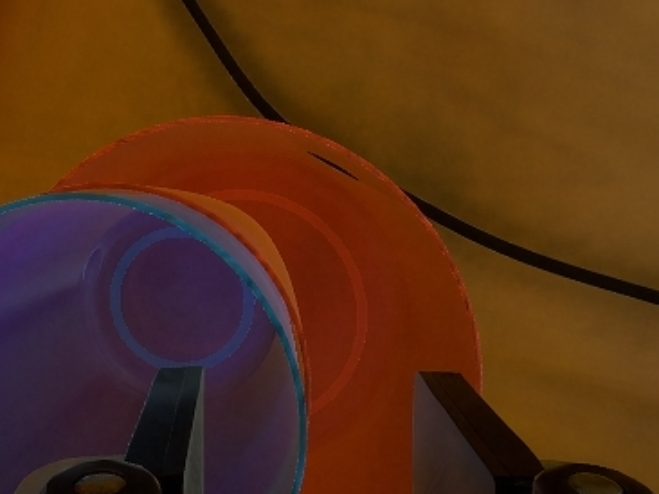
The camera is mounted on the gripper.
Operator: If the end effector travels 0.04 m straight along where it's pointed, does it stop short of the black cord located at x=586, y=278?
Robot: yes
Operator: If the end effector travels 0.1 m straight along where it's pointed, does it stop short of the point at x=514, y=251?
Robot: no
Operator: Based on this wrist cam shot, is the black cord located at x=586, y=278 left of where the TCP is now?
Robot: no
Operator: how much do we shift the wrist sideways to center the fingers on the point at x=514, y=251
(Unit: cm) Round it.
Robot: For the fingers to line up with the point at x=514, y=251, the hand should shift 6 cm to the right.
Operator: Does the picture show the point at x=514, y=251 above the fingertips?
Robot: Yes.
